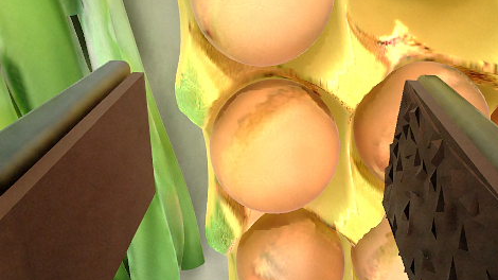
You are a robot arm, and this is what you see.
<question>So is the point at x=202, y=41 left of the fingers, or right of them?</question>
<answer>Left.</answer>
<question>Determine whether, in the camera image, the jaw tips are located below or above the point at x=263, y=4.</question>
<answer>Below.</answer>
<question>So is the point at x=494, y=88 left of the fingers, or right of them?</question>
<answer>Right.</answer>
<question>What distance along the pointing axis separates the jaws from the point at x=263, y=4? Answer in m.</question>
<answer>0.047 m.</answer>
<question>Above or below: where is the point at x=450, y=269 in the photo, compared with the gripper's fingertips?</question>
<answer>Below.</answer>
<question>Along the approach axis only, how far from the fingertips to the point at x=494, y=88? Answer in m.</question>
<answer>0.062 m.</answer>
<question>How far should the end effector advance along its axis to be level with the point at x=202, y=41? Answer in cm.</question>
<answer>7.0 cm.</answer>
